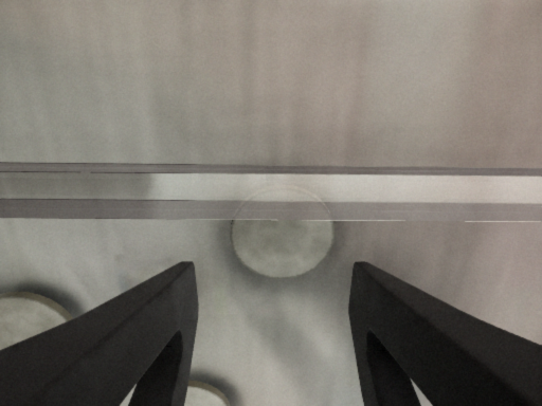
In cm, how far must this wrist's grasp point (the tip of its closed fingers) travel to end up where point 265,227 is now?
1.3

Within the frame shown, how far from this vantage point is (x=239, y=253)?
0.083 m

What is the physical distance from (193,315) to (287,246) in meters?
0.026

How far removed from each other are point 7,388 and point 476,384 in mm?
41

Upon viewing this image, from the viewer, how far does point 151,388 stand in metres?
0.062

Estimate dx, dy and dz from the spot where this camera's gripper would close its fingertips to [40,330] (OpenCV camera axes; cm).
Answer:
(-6.1, 1.4, 1.3)

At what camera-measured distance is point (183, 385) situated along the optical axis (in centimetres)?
6.8

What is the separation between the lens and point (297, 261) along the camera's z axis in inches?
3.33

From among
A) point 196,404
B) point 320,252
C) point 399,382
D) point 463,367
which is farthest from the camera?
point 196,404

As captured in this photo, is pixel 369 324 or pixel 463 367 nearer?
pixel 463 367

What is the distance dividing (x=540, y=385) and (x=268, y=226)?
57 millimetres

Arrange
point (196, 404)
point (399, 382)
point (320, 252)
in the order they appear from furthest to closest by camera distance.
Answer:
1. point (196, 404)
2. point (320, 252)
3. point (399, 382)

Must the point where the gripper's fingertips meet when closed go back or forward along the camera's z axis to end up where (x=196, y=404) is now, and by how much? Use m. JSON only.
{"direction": "forward", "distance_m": 0.026}

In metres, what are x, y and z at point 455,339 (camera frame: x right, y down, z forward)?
(0.020, 0.015, 0.038)

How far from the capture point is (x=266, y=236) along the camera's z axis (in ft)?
0.268

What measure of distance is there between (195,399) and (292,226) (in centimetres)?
6.4

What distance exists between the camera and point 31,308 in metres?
0.090

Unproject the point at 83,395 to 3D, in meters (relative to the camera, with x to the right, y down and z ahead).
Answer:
(-0.018, 0.019, 0.034)

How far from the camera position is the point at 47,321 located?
0.092 metres

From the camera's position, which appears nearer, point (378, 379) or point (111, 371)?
point (111, 371)

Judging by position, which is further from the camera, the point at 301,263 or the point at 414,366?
the point at 301,263

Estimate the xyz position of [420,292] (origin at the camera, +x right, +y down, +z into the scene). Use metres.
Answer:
(0.023, 0.014, 0.054)

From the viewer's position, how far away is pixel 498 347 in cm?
3.6

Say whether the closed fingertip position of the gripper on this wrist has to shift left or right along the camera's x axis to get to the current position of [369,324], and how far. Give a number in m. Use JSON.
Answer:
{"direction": "right", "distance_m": 0.017}

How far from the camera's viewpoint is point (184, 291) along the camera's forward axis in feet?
0.224

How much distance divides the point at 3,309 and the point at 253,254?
0.214ft

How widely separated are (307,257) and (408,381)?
32mm
